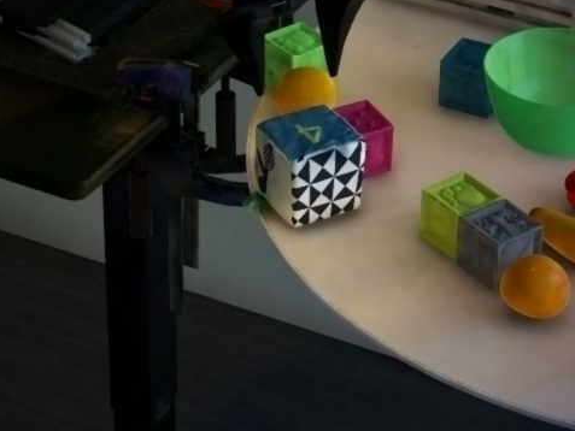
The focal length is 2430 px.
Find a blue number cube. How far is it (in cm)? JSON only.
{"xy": [317, 148], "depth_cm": 228.5}
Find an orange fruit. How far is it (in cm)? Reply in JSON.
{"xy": [547, 295], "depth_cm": 215.6}
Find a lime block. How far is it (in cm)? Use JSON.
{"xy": [445, 229], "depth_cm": 226.8}
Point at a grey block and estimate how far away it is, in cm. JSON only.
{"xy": [481, 249], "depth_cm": 222.8}
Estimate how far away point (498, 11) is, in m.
2.63
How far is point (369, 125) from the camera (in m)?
2.38
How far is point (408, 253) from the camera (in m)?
2.28
